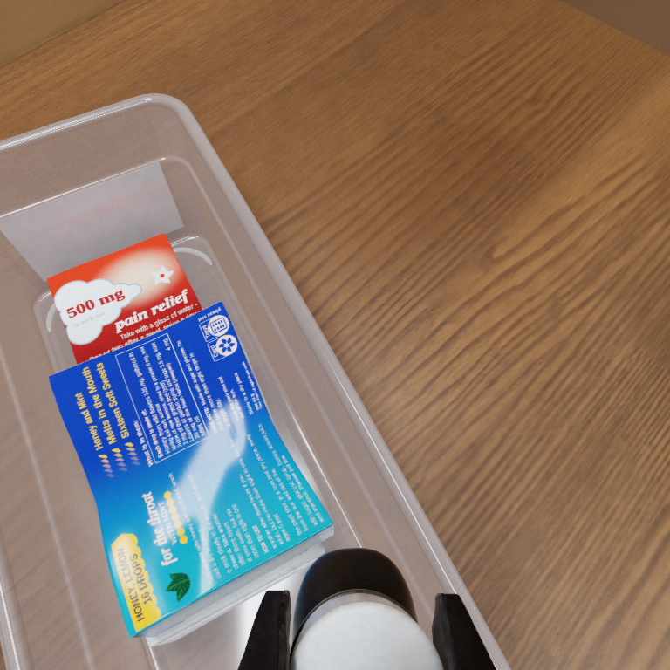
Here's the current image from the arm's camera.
Input: Is the gripper currently to the right of the blue box at [154, 458], so that it must move left?
Output: yes
Input: How far in the gripper's pointing direction does the blue box at [154, 458] lie beyond the fingertips?
Output: 91 mm or so.
